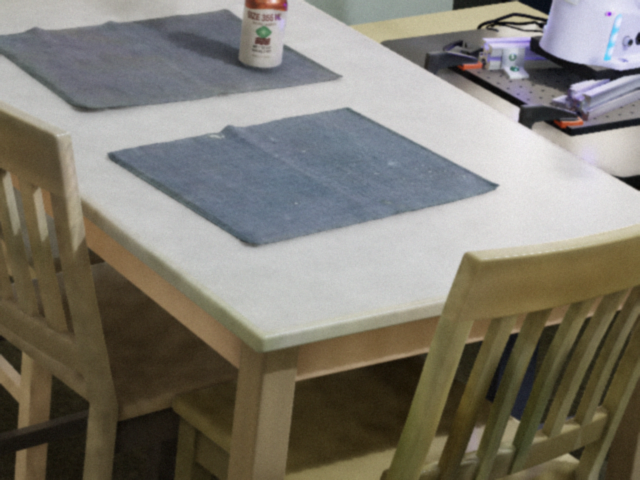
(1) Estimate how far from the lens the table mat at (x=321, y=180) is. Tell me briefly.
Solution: 3.07 meters or so.
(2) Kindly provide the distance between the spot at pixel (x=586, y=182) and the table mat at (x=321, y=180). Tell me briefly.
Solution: Close to 0.39 meters.
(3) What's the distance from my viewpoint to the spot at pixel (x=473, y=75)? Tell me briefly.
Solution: I'd estimate 3.56 meters.
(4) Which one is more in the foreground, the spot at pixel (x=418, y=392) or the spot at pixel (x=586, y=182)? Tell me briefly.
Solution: Should be the spot at pixel (x=418, y=392).
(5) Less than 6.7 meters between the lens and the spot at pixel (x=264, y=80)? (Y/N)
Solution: Y
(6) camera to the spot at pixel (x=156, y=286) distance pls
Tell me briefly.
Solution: Close to 2.88 meters.
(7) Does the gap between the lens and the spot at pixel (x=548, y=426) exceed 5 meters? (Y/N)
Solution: N
